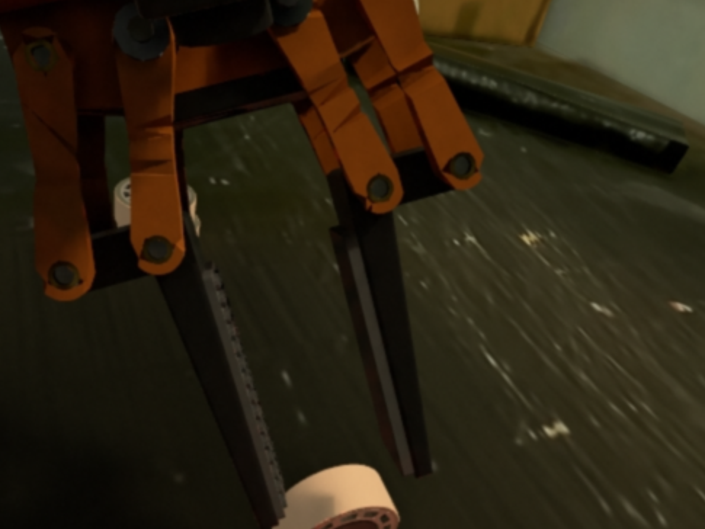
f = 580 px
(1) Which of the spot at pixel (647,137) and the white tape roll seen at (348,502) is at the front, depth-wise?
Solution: the white tape roll seen at (348,502)
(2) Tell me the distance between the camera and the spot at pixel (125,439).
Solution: 8.6 inches
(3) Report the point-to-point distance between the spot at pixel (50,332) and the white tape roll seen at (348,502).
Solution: 6.3 inches
